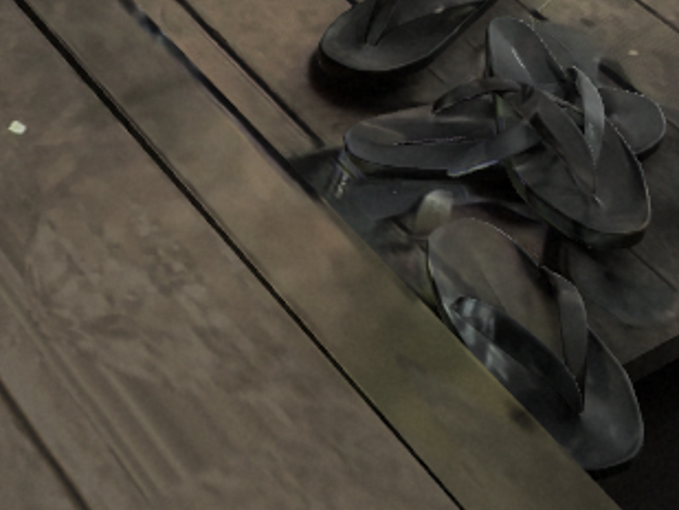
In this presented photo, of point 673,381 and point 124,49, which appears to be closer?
point 124,49

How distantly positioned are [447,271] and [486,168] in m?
0.120

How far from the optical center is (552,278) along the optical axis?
1195 millimetres

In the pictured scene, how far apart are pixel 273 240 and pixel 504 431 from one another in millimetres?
186

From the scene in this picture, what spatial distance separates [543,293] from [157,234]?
1.148ft

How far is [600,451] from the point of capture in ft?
3.673

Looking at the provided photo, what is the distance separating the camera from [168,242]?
3.194 feet

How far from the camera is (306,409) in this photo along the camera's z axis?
2.924ft

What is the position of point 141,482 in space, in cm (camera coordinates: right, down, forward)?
(-10.2, 11.7, 85.3)

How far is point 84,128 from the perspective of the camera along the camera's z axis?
1041 millimetres

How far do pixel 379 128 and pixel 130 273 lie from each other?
1.389ft

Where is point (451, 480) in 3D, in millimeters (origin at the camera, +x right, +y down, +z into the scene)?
(57, 115, 864)

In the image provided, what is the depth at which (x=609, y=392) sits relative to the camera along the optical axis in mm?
1159

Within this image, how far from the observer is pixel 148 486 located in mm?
851

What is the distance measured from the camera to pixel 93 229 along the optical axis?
0.978 m
